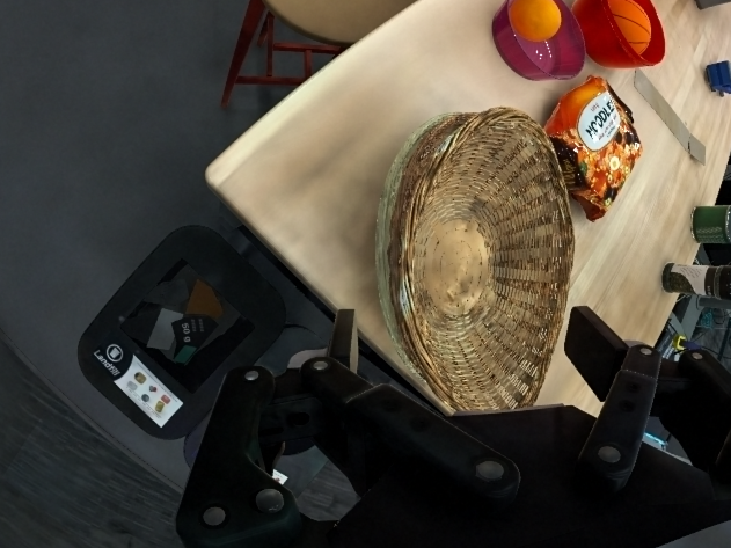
Question: Relative to the gripper's current aim, how far over and up or down is the orange packet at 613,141?
Answer: 9.1 inches to the right, then 2.9 inches up

Question: Say whether the arm needs to shift left or right to align with the spot at 341,229.
Answer: left

Question: Move the jaws to point at the spot at 315,106: how far each way?
Answer: 3.6 inches to the left, then 3.7 inches up

Question: Tell me how to nudge the arm so it's aiming right at the spot at 284,205.
Answer: 4.5 inches to the left, then 0.5 inches up

Question: Is the gripper's aim off the brown basket at 453,283 by no more than 0.9 inches? Reply YES or NO.
Answer: NO

